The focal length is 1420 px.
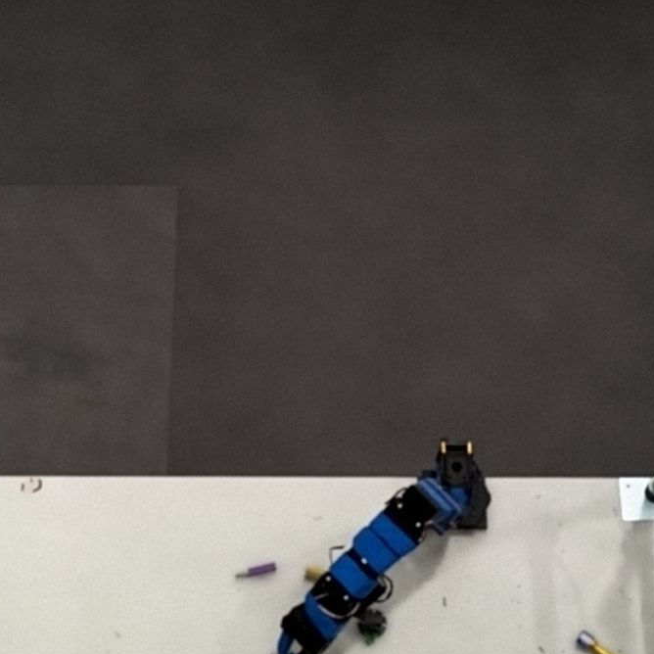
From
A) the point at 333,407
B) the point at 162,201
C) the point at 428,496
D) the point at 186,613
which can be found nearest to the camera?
the point at 428,496

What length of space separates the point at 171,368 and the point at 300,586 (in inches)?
40.63

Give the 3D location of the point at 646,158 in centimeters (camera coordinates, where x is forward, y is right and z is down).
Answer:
(321.9, 71.7, -37.9)

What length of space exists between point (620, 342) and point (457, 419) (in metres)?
0.394

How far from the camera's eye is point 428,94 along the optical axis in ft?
10.761

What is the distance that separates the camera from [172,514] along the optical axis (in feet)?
6.757

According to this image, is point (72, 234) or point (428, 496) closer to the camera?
point (428, 496)

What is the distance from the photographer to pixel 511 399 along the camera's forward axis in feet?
9.696

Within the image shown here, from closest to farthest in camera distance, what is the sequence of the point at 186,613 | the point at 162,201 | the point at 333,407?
the point at 186,613, the point at 333,407, the point at 162,201

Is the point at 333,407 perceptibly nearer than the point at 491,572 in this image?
No

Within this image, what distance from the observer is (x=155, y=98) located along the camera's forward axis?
3.259m

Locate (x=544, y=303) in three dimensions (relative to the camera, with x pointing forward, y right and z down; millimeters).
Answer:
(3055, 466, -51)

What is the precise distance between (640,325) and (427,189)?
0.553m

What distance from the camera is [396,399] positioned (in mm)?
2949

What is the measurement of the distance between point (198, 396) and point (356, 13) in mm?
1044

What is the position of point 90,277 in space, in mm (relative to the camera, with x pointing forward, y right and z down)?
(3054, -512, -107)

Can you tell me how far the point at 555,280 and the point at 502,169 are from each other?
295 millimetres

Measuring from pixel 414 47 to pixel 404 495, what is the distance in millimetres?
1744

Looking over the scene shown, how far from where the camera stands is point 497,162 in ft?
10.517

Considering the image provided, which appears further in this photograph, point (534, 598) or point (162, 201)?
point (162, 201)

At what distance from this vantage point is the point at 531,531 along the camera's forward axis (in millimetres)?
2063

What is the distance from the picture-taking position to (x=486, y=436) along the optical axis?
291.9cm

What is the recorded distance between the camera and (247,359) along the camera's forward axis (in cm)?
298.0
